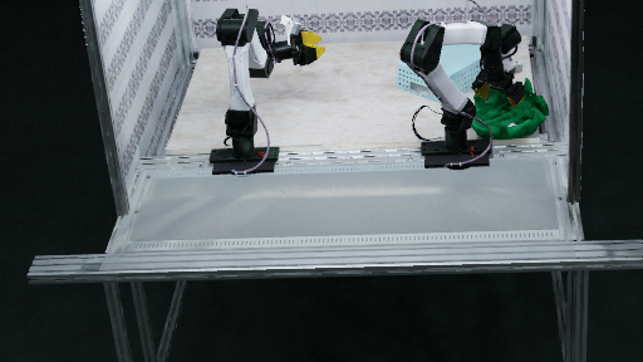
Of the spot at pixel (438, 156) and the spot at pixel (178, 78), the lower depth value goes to the spot at pixel (438, 156).
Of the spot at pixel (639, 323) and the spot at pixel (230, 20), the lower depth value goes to the spot at pixel (230, 20).
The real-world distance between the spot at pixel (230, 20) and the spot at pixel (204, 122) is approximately 49 centimeters.
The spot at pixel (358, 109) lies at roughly 411 centimeters from the camera.
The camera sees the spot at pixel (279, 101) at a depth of 420 centimeters.
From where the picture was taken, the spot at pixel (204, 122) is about 411 centimeters away.
